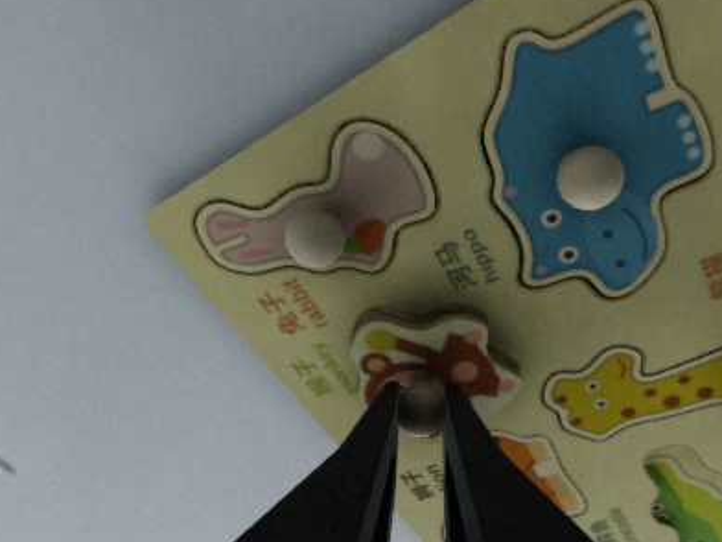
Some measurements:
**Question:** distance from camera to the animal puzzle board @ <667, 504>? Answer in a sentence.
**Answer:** The depth of the animal puzzle board @ <667, 504> is 14 cm.

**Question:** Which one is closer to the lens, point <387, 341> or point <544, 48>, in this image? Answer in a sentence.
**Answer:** Depth-wise, of point <387, 341> and point <544, 48>, the nearer is point <544, 48>.

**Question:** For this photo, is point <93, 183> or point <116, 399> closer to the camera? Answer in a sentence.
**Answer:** Of the two, point <93, 183> and point <116, 399>, the one nearest the camera is point <93, 183>.

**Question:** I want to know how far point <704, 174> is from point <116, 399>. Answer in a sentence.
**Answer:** Going straight from point <704, 174> to point <116, 399> covers 17 cm.

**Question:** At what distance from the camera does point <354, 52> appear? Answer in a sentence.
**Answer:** In this image, the depth of point <354, 52> is roughly 9 cm.

